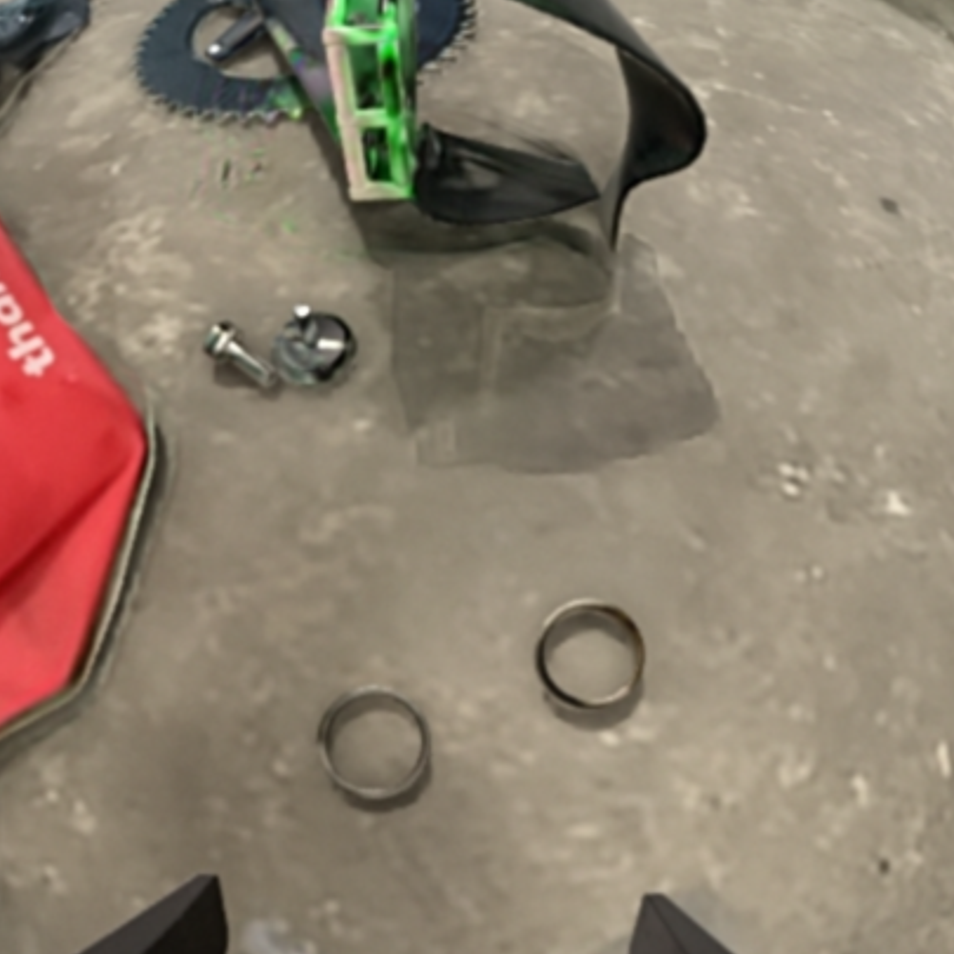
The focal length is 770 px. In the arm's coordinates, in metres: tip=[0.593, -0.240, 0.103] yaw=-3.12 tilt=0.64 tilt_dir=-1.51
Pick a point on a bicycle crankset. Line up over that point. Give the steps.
Bicycle crankset: pixel (328, 29)
Spot straight below the gripper: (448, 858)
Offset right in the image: about -0.036 m
Offset up in the image: about 0.206 m
Image right, in the arm's axes = (cos(yaw), sin(yaw)) = (cos(-3.12), sin(-3.12)) = (-1.000, -0.022)
Image up, in the arm's axes = (-sin(yaw), cos(yaw)) = (0.022, -1.000)
Move = offset right * image right + offset up * image up = -0.036 * (-1.000, -0.022) + 0.206 * (0.022, -1.000) = (0.041, -0.205) m
Goal = tip + move = (0.593, -0.240) + (0.041, -0.205) = (0.634, -0.445) m
Length of the move = sqrt(0.041^2 + (-0.205)^2) = 0.209 m
Lined up to begin with (within 0.02 m)? 0.209 >= 0.02, so no
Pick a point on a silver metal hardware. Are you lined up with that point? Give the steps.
Silver metal hardware: pixel (333, 354)
Spot straight below the gripper: (448, 858)
Offset right in the image: about -0.048 m
Offset up in the image: about 0.171 m
Image right, in the arm's axes = (cos(yaw), sin(yaw)) = (cos(-3.12), sin(-3.12)) = (-1.000, -0.022)
Image up, in the arm's axes = (-sin(yaw), cos(yaw)) = (0.022, -1.000)
Move = offset right * image right + offset up * image up = -0.048 * (-1.000, -0.022) + 0.171 * (0.022, -1.000) = (0.052, -0.170) m
Goal = tip + move = (0.593, -0.240) + (0.052, -0.170) = (0.645, -0.410) m
Length of the move = sqrt(0.052^2 + (-0.170)^2) = 0.178 m
Lined up (within 0.02 m)? 0.178 >= 0.02, so no
